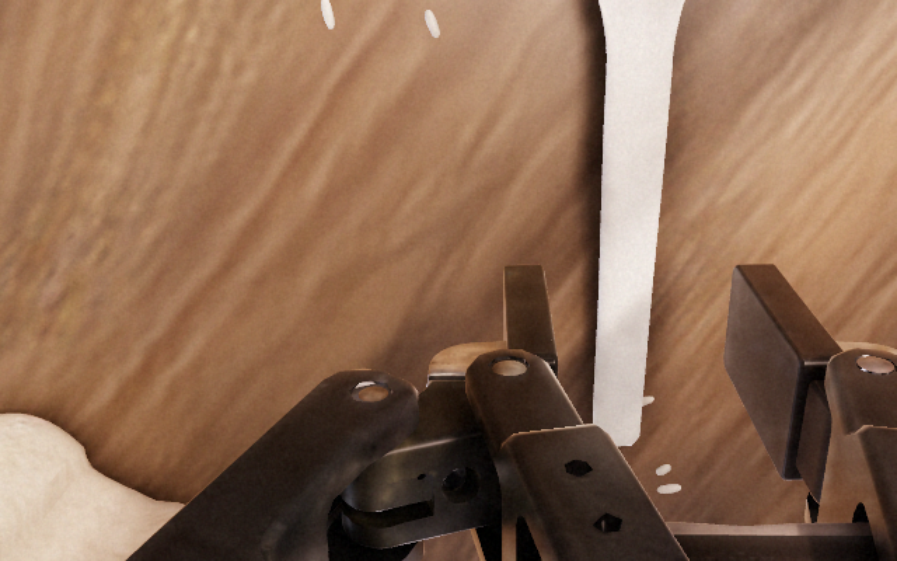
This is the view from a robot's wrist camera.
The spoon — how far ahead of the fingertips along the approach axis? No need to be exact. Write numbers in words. one inch
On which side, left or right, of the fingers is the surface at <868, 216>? right
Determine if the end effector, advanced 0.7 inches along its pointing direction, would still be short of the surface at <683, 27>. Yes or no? yes
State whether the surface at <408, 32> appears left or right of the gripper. left
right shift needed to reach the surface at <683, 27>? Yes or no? yes
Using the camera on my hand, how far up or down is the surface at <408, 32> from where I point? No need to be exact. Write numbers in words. up two inches
